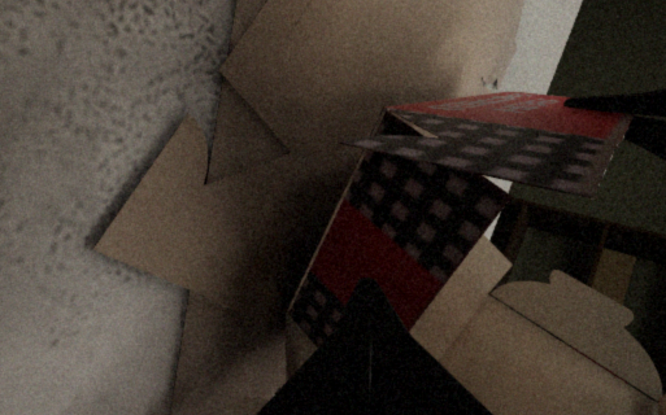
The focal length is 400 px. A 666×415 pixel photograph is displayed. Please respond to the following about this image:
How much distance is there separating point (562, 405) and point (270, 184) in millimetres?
236

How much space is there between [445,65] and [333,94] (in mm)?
149

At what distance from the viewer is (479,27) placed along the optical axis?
354mm

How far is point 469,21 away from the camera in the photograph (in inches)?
13.07

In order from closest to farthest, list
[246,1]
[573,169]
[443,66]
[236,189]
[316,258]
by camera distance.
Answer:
[573,169] < [246,1] < [236,189] < [316,258] < [443,66]

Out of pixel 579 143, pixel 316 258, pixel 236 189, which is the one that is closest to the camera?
pixel 579 143

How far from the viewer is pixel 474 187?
0.469 feet

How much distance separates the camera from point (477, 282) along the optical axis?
34.9 centimetres

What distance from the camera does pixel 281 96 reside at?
183 millimetres

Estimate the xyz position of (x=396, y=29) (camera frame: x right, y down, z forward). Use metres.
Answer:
(0.039, -0.111, 0.245)

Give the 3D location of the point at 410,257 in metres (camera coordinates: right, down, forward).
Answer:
(0.032, 0.020, 0.167)

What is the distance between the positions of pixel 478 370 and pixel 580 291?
0.136 m

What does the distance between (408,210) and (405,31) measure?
0.148 meters

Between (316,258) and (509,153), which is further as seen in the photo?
(316,258)

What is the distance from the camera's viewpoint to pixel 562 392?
27.4cm

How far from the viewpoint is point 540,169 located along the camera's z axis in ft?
0.290

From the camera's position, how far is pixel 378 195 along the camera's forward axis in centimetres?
17.1

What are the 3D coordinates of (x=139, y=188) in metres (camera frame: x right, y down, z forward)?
(-0.068, -0.007, 0.140)

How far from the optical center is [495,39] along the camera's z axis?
0.396 meters

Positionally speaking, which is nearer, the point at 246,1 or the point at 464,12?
the point at 246,1

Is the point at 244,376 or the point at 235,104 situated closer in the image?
the point at 235,104

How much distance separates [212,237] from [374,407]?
10.6 centimetres
